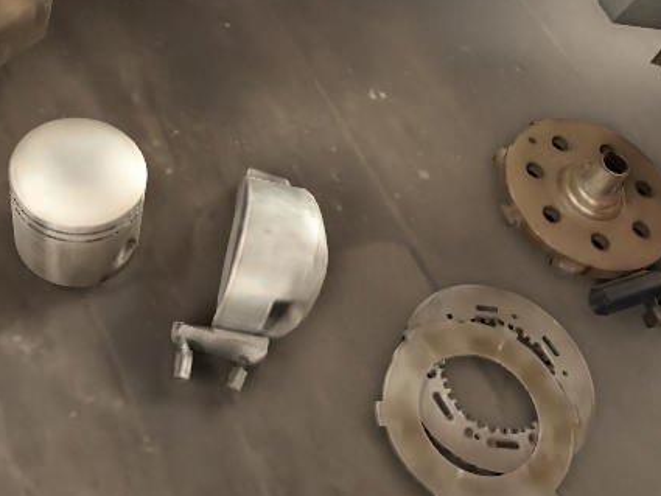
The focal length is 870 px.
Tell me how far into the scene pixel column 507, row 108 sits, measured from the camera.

53.5 cm.

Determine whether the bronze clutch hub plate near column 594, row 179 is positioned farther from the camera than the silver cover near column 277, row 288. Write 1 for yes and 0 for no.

1

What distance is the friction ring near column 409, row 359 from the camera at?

42.2 cm.

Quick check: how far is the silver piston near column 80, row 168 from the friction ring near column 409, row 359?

17.9 cm.

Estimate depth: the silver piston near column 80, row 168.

37.0 cm.

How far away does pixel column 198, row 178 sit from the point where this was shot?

45.1 cm.

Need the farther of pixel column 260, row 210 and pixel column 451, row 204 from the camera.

Pixel column 451, row 204.

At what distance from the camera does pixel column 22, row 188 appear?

36.0 cm.

